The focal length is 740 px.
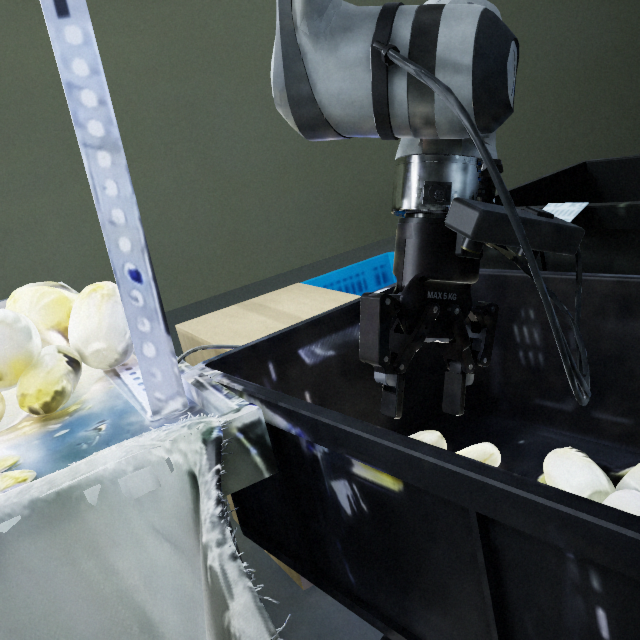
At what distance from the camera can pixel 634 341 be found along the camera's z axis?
2.581 feet

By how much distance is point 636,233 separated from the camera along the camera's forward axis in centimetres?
84.6

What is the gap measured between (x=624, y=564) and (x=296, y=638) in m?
1.33

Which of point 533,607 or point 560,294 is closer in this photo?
point 533,607

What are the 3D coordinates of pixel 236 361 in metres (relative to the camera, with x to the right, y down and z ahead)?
(-0.095, 0.047, 0.844)

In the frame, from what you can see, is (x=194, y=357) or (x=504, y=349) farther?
(x=194, y=357)

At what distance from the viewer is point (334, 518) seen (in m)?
0.67

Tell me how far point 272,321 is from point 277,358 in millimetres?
903

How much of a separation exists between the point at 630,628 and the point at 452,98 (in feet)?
1.05

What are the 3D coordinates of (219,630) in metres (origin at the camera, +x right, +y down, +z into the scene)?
(-0.073, 0.224, 0.533)

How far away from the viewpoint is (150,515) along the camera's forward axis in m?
0.56

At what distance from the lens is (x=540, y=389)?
3.022 feet

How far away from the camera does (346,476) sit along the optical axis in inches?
24.65

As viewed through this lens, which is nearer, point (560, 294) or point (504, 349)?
point (560, 294)

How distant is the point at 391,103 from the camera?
52.7cm

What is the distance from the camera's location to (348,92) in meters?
0.53

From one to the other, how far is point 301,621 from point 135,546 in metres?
1.19

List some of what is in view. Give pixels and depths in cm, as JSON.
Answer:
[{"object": "slotted angle post", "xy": [82, 58], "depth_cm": 60.6}]
